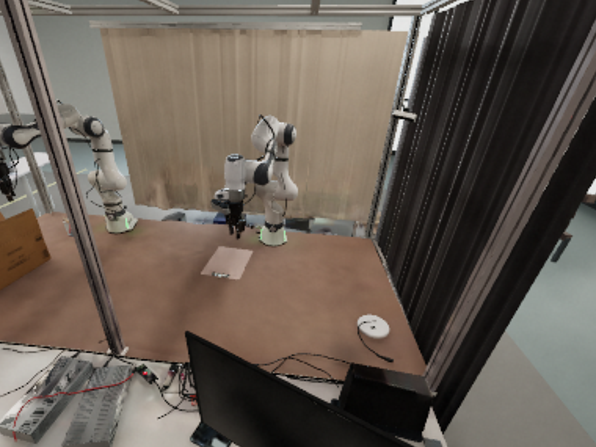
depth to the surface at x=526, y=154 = 0.905 m
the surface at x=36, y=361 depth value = 0.980 m
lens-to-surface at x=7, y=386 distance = 0.879 m
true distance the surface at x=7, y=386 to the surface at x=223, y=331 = 0.772 m
